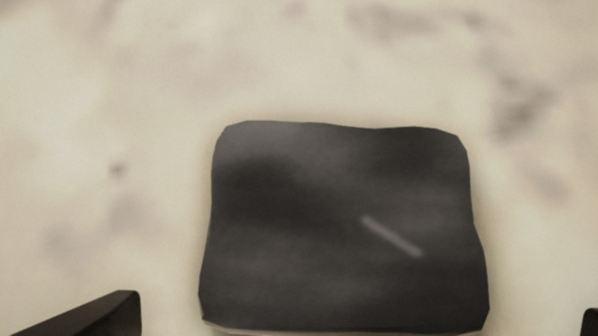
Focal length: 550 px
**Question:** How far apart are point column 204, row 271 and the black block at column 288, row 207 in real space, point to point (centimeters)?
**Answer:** 2.7

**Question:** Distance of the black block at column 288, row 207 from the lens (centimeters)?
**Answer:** 14.8

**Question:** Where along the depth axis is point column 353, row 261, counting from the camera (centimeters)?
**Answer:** 14.3

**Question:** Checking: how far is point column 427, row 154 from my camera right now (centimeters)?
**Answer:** 15.5

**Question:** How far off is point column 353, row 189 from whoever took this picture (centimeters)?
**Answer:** 15.0

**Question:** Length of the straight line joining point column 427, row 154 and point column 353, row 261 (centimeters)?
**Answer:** 3.8

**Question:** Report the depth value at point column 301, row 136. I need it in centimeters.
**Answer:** 15.8

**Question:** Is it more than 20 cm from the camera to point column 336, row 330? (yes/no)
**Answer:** no

